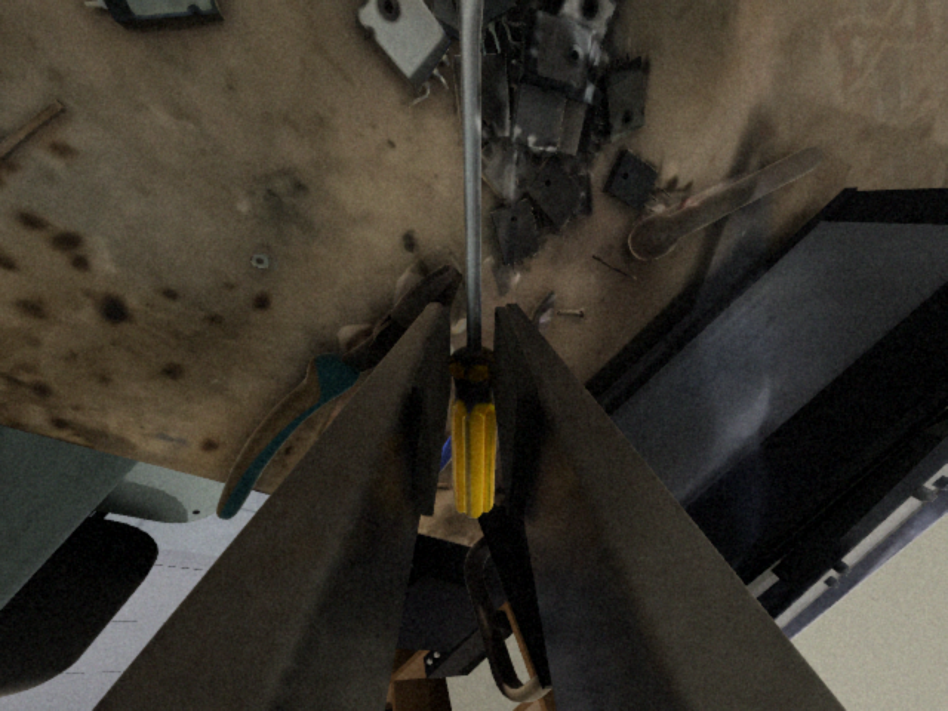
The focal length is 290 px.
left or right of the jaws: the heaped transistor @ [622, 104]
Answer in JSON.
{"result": "right"}
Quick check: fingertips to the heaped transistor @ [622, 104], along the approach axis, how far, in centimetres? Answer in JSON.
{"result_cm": 7.9}
